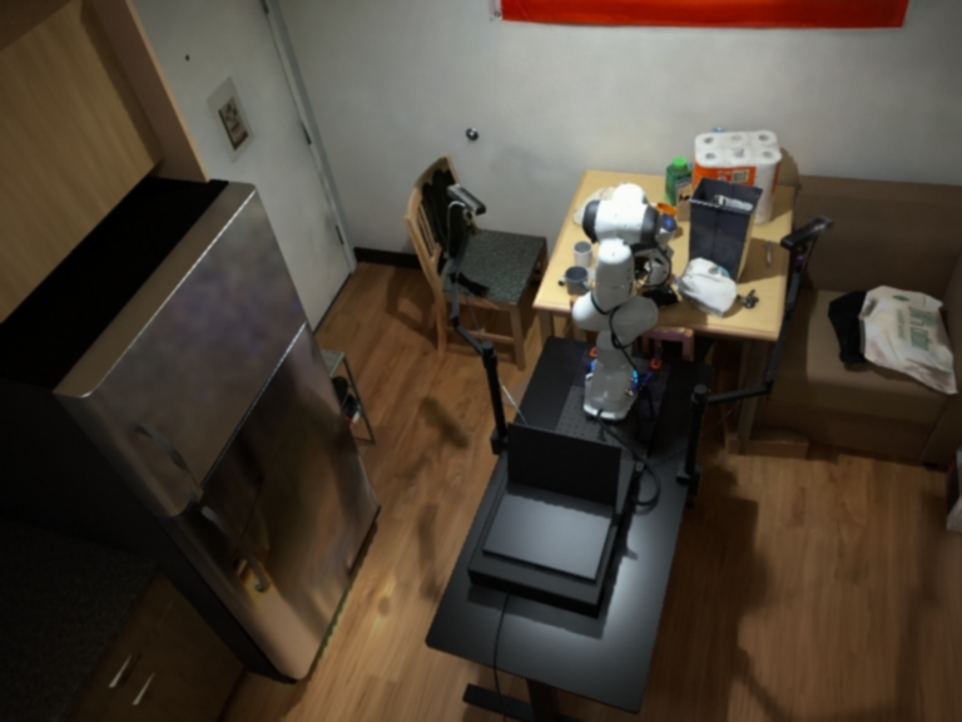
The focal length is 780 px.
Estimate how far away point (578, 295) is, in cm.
296.5
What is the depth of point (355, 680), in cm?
288.2
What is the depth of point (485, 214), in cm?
394.2
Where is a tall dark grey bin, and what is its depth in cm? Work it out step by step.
Position in the image: (709, 236)
Endpoints: (690, 221), (751, 236)
Apparent span = √((751 − 690)² + (236 − 221)²) = 63 px
Real span ≈ 24.1 cm
Distance = focal length × real span ÷ apparent span = 780 × 24.1 ÷ 63 = 298.4 cm
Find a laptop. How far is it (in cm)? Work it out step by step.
Position in the image: (543, 498)
Endpoints: (540, 567), (568, 434)
Apparent span = √((568 − 540)² + (567 − 434)²) = 136 px
Real span ≈ 37.6 cm
Distance = focal length × real span ÷ apparent span = 780 × 37.6 ÷ 136 = 215.6 cm
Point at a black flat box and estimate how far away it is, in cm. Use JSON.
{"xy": [586, 594], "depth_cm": 208.2}
